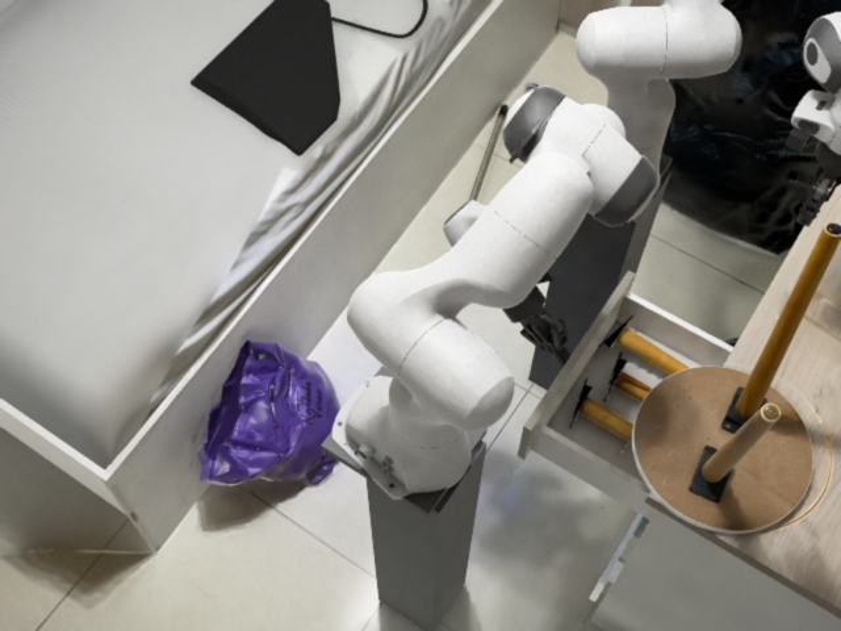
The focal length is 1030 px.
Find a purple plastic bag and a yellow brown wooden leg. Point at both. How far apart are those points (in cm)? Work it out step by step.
Purple plastic bag: pixel (283, 398), depth ≈ 231.2 cm
Yellow brown wooden leg: pixel (715, 476), depth ≈ 154.4 cm
Gap in the image plane ≈ 75.5 cm
Depth gap = 231.2 − 154.4 = 76.8 cm
Total distance = √(gap in the image plane² + depth gap²) = √(75.5² + 76.8²) = 107.7 cm
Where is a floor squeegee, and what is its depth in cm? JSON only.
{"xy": [505, 109], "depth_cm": 300.0}
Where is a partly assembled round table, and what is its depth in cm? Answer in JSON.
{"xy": [752, 492], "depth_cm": 158.7}
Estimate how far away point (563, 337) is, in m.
1.835
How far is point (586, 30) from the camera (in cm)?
158.1
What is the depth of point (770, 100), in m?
2.338
